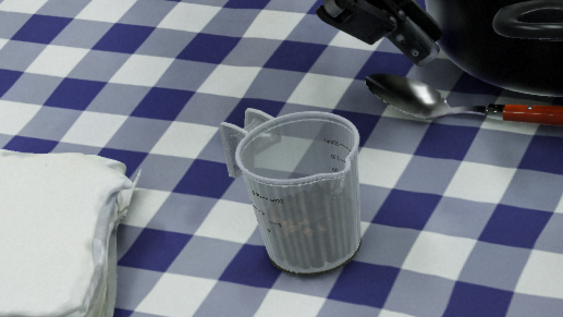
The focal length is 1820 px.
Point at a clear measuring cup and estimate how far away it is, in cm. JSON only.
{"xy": [323, 224], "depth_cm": 120.9}
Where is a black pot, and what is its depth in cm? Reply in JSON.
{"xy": [554, 44], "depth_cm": 132.5}
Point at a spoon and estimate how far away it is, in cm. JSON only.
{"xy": [432, 105], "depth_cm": 138.6}
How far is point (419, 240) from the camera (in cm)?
125.5
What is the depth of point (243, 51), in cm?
149.1
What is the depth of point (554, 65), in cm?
133.7
